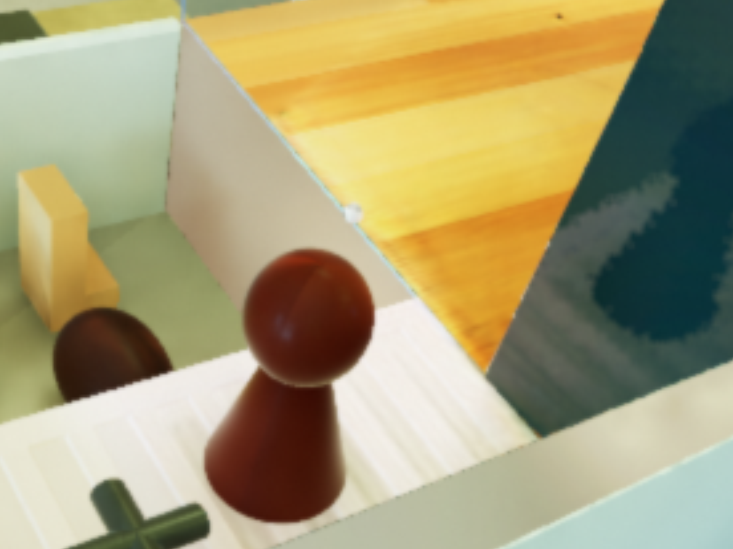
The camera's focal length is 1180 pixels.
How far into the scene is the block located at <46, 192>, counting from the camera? 43 cm.
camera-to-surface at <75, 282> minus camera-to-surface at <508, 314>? 7 cm.
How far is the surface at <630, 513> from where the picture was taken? 21 cm.
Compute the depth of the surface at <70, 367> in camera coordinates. 41 cm.
